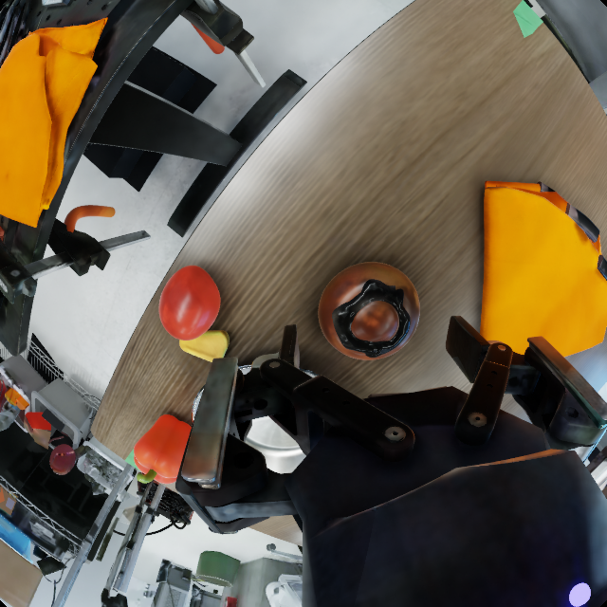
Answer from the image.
Input: Estimate how far from the lens the clamp near [83, 255] is. I need it in centimeters. Return JSON.
Output: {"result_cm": 24.2}
Input: Estimate how far from the lens the surface at [177, 168] is. I need it in centimeters. Return JSON.
Output: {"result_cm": 80.3}
Input: Estimate how far from the lens the red tomato near [189, 289] is. I need it in centimeters. Return JSON.
Output: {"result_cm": 16.0}
